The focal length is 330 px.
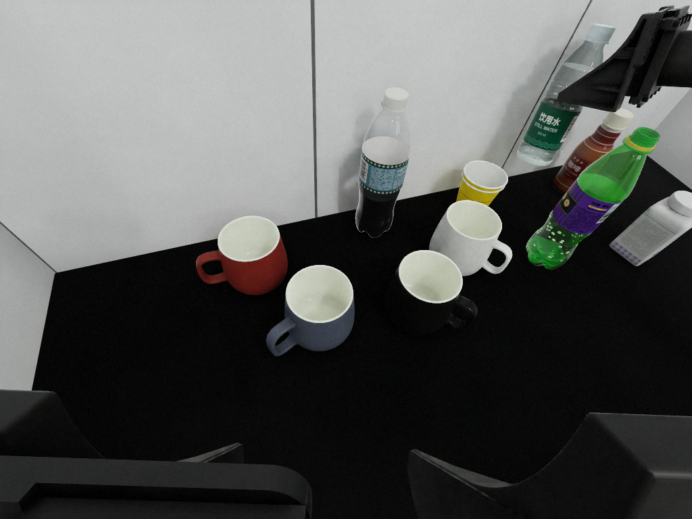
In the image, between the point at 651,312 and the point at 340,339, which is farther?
the point at 651,312

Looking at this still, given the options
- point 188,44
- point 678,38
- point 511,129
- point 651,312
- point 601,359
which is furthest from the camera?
point 511,129

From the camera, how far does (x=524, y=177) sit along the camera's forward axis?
70.2 cm

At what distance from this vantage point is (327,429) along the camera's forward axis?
0.383 metres

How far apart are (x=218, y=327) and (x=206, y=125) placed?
264 millimetres

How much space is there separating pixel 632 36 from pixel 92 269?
77.4cm

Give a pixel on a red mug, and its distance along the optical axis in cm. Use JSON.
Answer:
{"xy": [261, 251], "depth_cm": 52.4}

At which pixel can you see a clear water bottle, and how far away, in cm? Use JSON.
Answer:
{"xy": [547, 122], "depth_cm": 49.2}

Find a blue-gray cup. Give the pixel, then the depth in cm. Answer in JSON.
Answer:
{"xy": [313, 303], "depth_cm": 47.7}

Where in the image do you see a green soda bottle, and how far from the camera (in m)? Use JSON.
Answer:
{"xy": [593, 197], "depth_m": 0.427}

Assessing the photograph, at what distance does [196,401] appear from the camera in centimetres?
39.3

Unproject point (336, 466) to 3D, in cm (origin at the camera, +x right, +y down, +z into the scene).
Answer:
(-1.0, 23.0, 36.1)

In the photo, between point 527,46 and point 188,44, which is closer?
point 188,44

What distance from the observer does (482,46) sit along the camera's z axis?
44.7 cm

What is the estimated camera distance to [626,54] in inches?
15.17

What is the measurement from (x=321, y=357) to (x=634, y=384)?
0.423 metres

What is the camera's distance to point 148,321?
0.451 meters

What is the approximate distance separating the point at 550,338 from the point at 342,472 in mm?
344

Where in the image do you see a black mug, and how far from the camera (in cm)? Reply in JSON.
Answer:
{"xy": [430, 276], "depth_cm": 48.1}

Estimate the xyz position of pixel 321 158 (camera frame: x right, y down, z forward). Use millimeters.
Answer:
(-38, -154, 498)

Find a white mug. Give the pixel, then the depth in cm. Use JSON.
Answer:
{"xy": [479, 229], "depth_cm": 53.6}

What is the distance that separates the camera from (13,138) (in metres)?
0.343

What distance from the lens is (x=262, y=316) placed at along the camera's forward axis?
466mm
